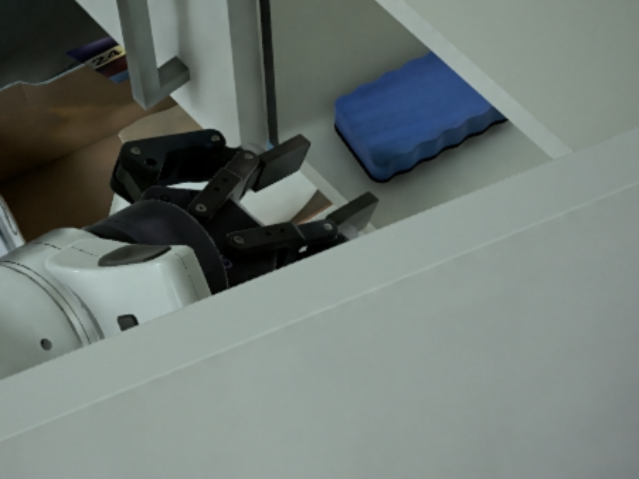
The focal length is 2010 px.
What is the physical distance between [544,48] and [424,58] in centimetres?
24.8

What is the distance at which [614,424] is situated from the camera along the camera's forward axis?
78.3cm

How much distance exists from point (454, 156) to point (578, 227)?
512mm

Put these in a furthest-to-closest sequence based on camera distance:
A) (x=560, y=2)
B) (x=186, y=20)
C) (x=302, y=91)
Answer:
1. (x=302, y=91)
2. (x=186, y=20)
3. (x=560, y=2)

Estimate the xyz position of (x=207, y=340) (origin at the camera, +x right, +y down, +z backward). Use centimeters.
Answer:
(-3.3, 3.0, -59.6)

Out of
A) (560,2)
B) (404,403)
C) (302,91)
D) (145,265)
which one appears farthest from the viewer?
(302,91)

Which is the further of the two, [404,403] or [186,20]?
[186,20]

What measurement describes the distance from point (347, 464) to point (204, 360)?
126 mm

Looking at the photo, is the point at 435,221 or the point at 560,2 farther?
the point at 560,2

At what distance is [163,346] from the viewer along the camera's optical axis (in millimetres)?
595

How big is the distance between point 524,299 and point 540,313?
1.7 cm

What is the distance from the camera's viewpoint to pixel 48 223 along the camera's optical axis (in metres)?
1.70

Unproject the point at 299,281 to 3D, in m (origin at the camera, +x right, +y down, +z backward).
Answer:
(-0.006, 0.013, -0.605)

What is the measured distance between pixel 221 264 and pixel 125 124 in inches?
31.93

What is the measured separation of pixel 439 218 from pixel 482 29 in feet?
1.01

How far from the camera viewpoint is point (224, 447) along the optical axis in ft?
2.13

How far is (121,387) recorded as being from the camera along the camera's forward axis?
1.930 feet

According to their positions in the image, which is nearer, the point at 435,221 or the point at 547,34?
the point at 435,221

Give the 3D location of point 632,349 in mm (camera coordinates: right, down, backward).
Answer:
(113, 40, -728)

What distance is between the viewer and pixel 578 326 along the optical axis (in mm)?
691

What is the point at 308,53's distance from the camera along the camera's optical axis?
1.18m

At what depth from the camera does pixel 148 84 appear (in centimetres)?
111.6

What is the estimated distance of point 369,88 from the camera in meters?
1.14
